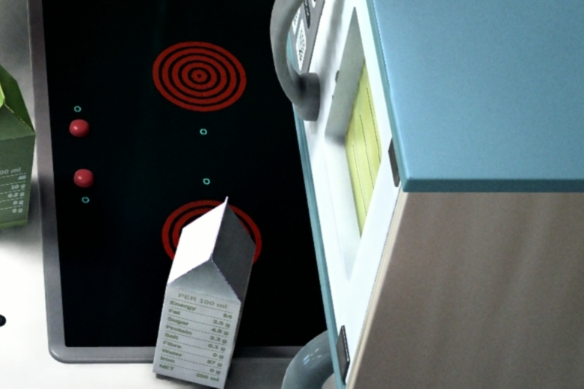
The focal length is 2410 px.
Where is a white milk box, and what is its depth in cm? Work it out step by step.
Location: (197, 297)
Edges: (167, 281), (245, 297)
Size in pixels = √((245 − 167)² + (297 − 281)²) = 80 px
Real size ≈ 3.8 cm
Distance = focal length × real size ÷ size in pixels = 2410 × 3.8 ÷ 80 = 114.5 cm
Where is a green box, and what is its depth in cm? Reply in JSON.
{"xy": [1, 189], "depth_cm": 124.0}
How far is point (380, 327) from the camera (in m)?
0.861
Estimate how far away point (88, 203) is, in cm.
128.0
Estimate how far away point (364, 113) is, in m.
0.919
